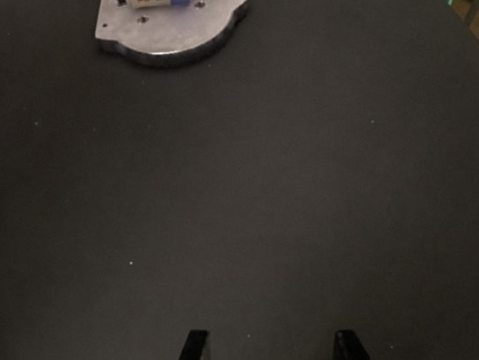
In the wrist camera frame, the gripper points at the silver metal plate at x=116, y=24 by going up.
To center the spot at x=167, y=199 on the tool axis, the gripper moves 8.3 centimeters left and 3.4 centimeters up.
To center the spot at x=109, y=233 on the tool axis, the gripper moves 13.1 centimeters left and 0.5 centimeters up.
The side-to-side move that centers the gripper on the silver metal plate at x=116, y=24 is 17.0 centimeters left.
Moving straight along its axis, the tool tip reaches the level of the silver metal plate at x=116, y=24 after 28.0 centimeters.
In image space, the end effector points at the spot at x=351, y=72 after moving up.
